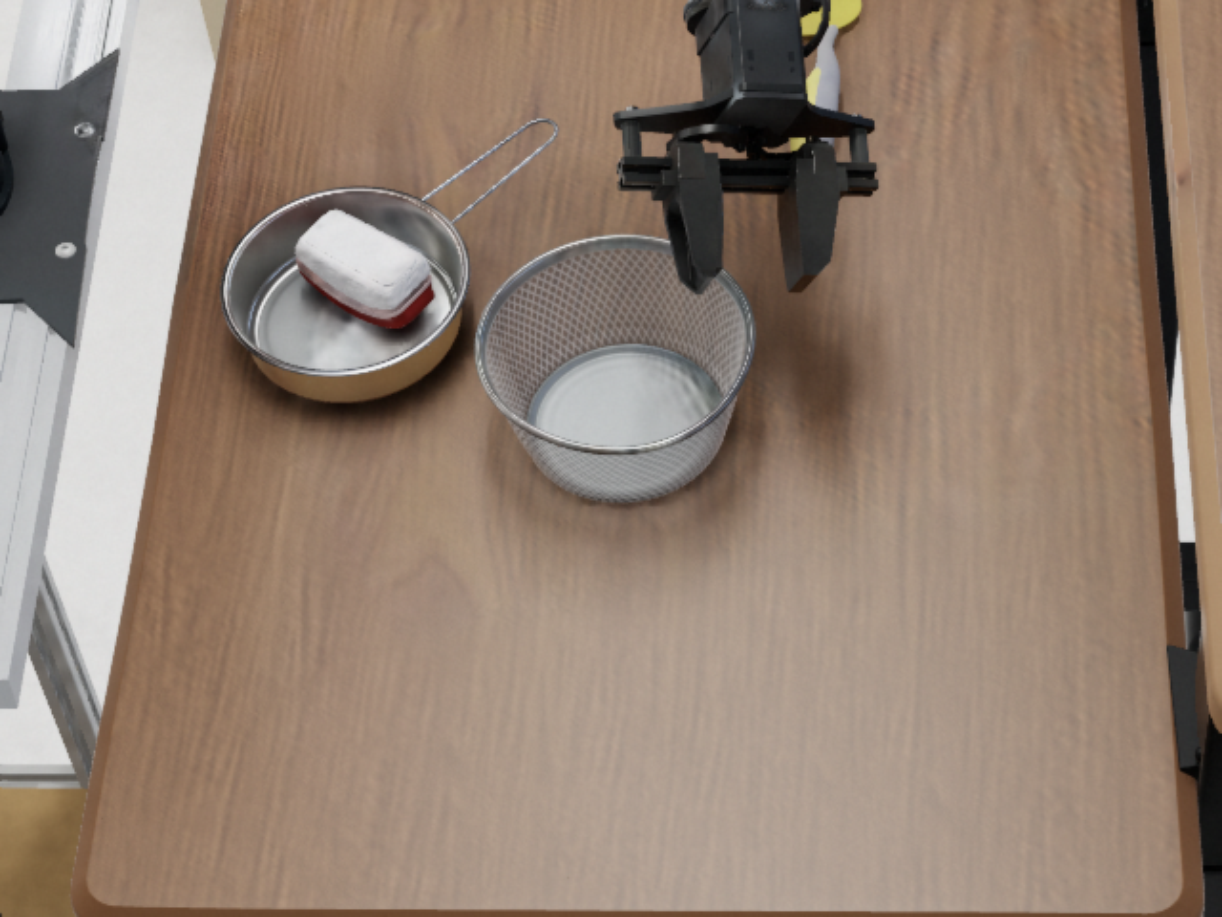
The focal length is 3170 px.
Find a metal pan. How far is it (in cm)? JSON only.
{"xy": [337, 344], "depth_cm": 132.7}
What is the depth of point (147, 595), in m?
1.257
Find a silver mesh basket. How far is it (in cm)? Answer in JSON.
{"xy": [617, 344], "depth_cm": 131.2}
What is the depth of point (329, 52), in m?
1.437
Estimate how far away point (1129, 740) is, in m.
1.180
